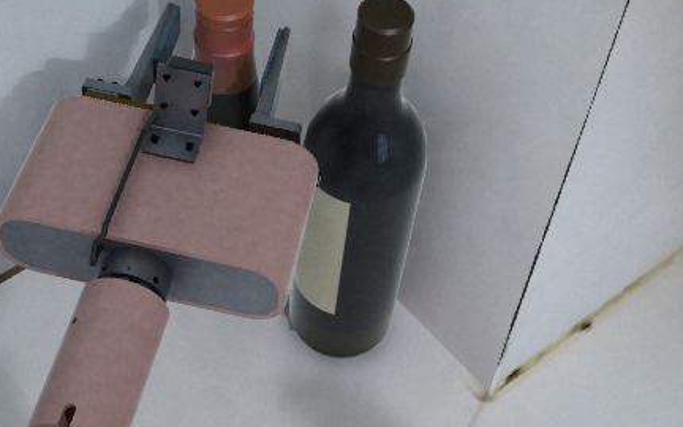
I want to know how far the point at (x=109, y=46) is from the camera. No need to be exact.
81 cm

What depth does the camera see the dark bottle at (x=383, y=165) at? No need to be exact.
71 cm

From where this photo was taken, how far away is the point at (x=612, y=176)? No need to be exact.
74 cm

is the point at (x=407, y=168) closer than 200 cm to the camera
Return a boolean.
true

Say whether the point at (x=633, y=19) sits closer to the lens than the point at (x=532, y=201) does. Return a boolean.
true

